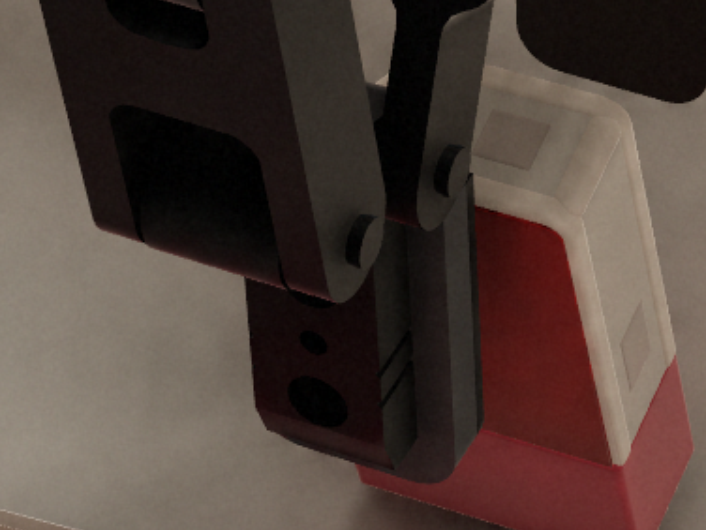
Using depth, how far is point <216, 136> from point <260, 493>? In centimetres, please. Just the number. 10.6
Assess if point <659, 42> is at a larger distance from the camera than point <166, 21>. yes
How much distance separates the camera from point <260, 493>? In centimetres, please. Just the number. 63.0
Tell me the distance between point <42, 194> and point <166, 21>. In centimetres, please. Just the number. 16.1
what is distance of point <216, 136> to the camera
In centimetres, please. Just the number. 53.0
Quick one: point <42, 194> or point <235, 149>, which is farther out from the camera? point <42, 194>
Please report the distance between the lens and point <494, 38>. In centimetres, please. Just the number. 68.2
